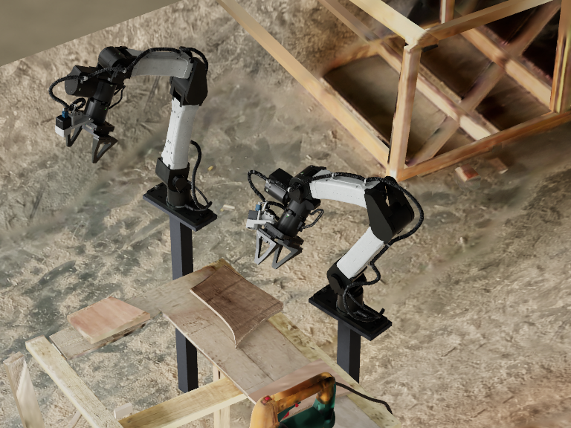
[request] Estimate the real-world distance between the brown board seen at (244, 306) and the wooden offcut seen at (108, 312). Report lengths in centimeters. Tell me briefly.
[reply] Straight line: 33 centimetres.
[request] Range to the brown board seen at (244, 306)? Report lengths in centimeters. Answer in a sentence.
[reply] It's about 401 centimetres away.
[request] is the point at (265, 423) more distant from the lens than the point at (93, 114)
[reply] No
